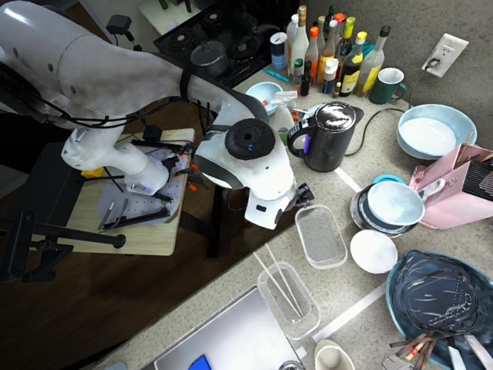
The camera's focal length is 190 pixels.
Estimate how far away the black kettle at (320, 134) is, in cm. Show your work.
True span ≈ 24.8 cm
Opposite edges: (306, 164), (336, 101)
Span in pixels = √((336 - 306)² + (164 - 101)²) = 70 px
Depth = focal length × true span / span in pixels = 190 × 24.8 / 70 = 67.3 cm
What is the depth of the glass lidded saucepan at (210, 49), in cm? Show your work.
True span ≈ 18.9 cm
Opposite edges: (194, 64), (220, 41)
Span in pixels = √((220 - 194)² + (64 - 41)²) = 35 px
Depth = focal length × true span / span in pixels = 190 × 18.9 / 35 = 102.6 cm
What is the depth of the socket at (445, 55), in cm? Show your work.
True span ≈ 7.3 cm
Opposite edges: (434, 48), (454, 61)
Span in pixels = √((454 - 434)² + (61 - 48)²) = 24 px
Depth = focal length × true span / span in pixels = 190 × 7.3 / 24 = 57.8 cm
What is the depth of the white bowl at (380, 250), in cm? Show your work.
True span ≈ 12.8 cm
Opposite edges: (361, 267), (385, 235)
Span in pixels = √((385 - 361)² + (267 - 235)²) = 40 px
Depth = focal length × true span / span in pixels = 190 × 12.8 / 40 = 60.8 cm
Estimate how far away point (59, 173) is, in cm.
102.2
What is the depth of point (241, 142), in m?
0.263
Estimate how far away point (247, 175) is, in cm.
28.4
